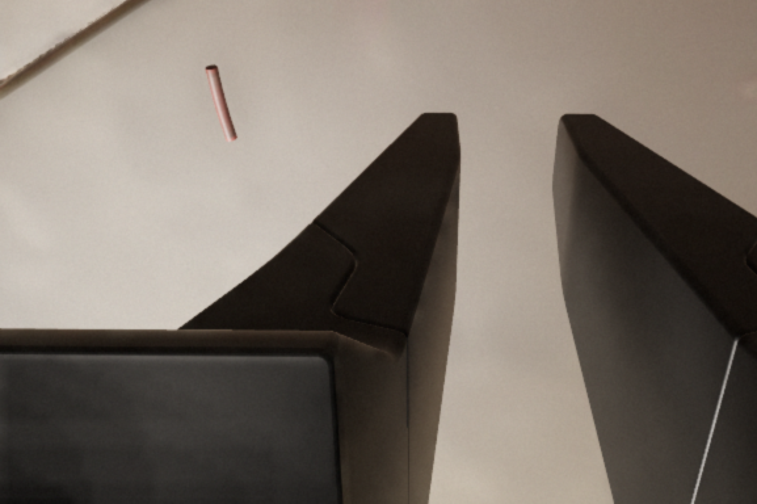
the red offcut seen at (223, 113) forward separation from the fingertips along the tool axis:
2.1 inches
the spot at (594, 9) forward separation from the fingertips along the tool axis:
2.1 inches
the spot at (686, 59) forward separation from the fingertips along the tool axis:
2.1 inches
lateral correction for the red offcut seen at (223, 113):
Left 1.8 inches
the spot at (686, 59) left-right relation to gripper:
Right
